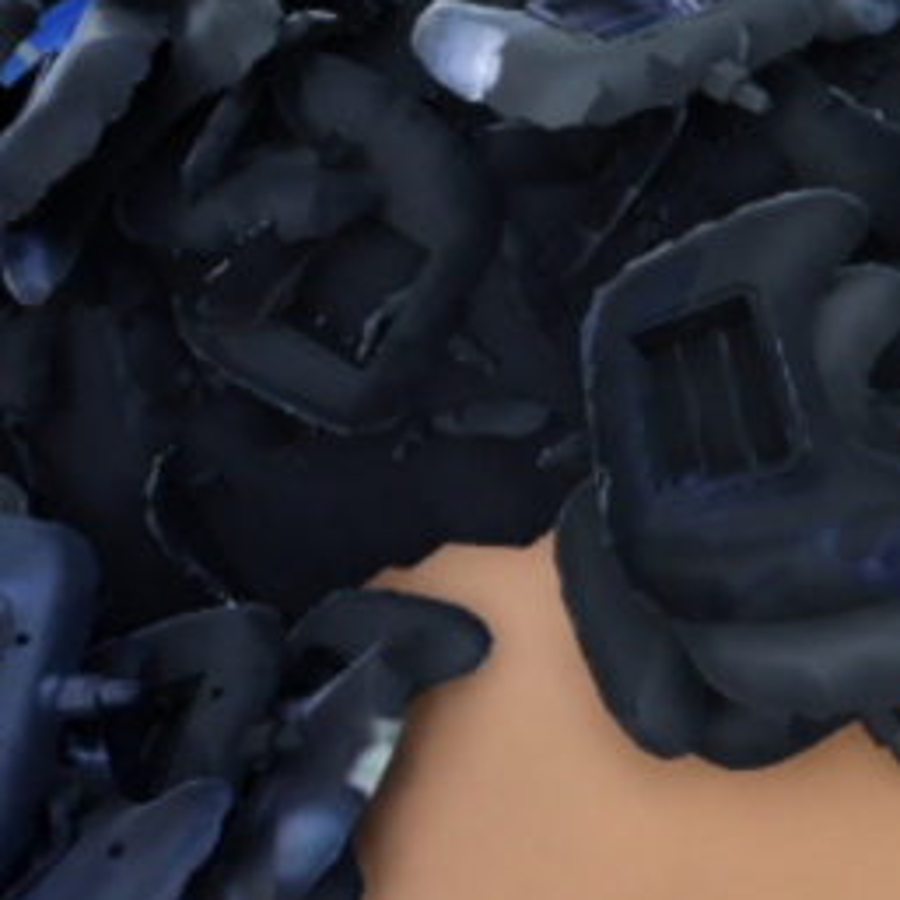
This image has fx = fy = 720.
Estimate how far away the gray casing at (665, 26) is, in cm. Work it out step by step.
Real span: about 12.3 cm
Edge pixels: (414, 49), (815, 13)
Span in the image = sqrt((815 - 414)^2 + (49 - 13)^2) = 403 px
Distance from the camera = focal length * real span / span in the image = 720 * 12.3 / 403 = 22.0 cm
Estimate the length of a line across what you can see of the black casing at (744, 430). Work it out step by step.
Real span: about 11.4 cm
Edge pixels: (667, 241), (820, 616)
Span in the image = sqrt((820 - 667)^2 + (616 - 241)^2) = 405 px
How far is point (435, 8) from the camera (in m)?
0.229
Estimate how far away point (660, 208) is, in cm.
24.8
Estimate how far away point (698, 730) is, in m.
0.205
